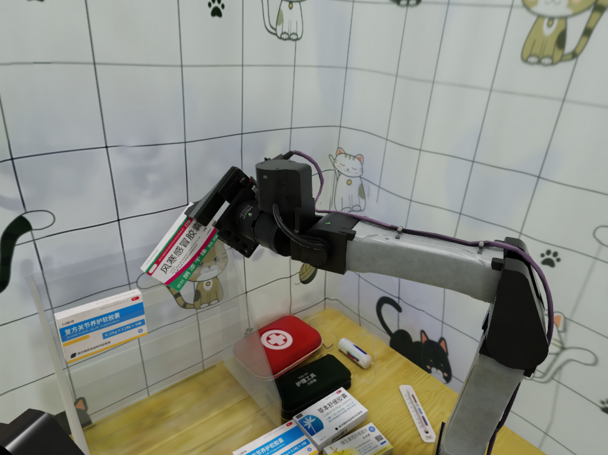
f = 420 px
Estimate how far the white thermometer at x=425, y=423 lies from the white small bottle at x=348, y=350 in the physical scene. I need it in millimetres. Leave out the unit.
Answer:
225
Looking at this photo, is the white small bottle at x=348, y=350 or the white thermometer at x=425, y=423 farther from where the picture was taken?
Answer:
white small bottle
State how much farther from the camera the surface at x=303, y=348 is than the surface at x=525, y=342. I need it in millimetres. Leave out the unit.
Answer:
481
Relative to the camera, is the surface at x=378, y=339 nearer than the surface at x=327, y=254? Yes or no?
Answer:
no
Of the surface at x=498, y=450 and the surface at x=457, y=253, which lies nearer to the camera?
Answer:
surface at x=457, y=253
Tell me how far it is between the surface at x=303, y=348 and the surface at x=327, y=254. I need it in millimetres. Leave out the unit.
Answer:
477
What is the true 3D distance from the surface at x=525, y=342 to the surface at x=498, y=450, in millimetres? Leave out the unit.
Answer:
448
